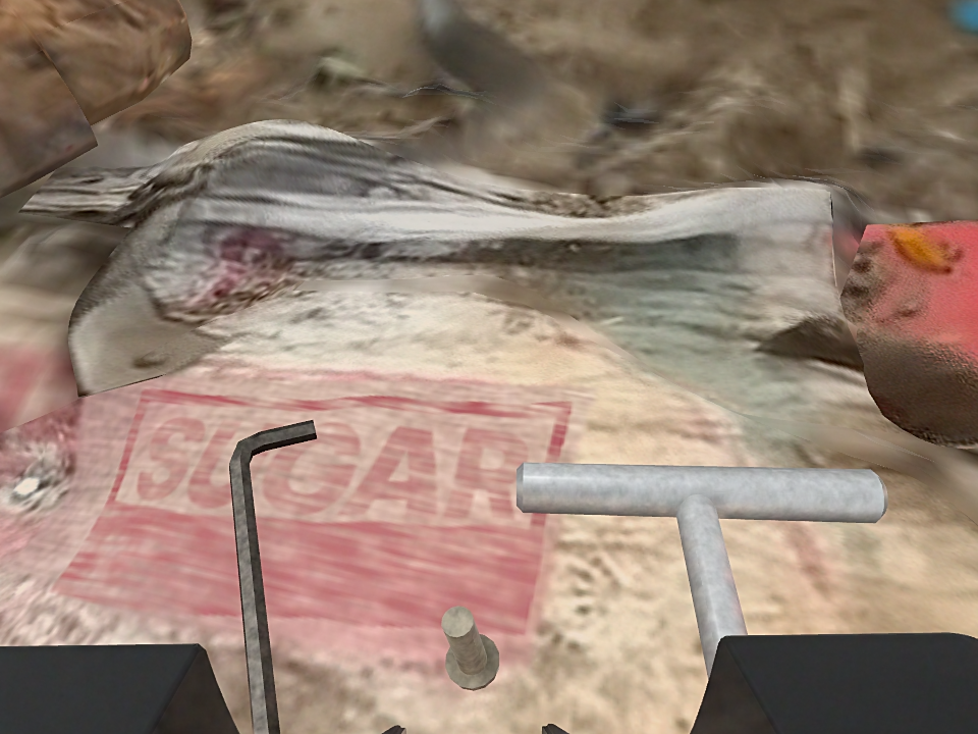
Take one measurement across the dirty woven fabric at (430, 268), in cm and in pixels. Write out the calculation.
Actual size ≈ 32.3 cm
Endpoints: (110, 254), (837, 287)
Size in the image = √((837 − 110)² + (287 − 254)²) = 728 px
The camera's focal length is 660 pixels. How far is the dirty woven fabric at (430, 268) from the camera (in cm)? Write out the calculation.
Depth = focal length × actual size / size in the image = 660 × 32.3 / 728 = 29.3 cm
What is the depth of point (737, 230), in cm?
30.7
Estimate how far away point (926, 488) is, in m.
0.199
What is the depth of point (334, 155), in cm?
33.1
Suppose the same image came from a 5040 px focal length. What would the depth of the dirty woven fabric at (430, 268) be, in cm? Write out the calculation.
Depth = focal length × actual size / size in the image = 5040 × 32.3 / 728 = 223.6 cm
